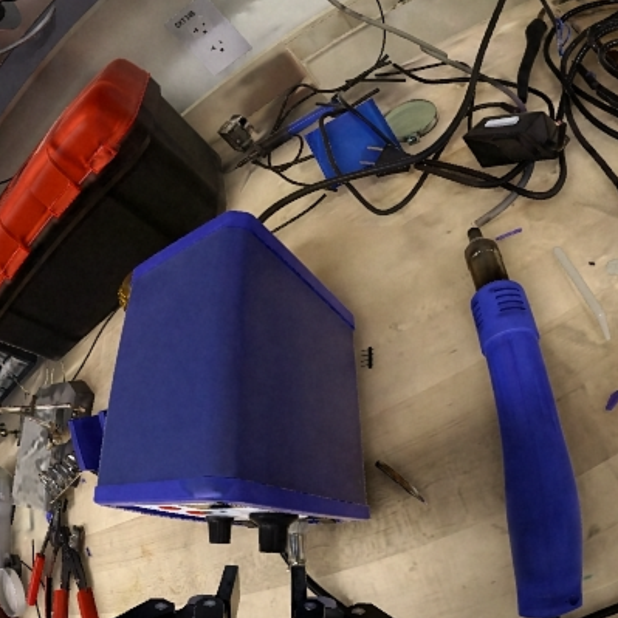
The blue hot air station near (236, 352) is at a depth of 7 inches.
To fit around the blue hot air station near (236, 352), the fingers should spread 6 inches.
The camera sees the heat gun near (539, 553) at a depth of 5 inches.
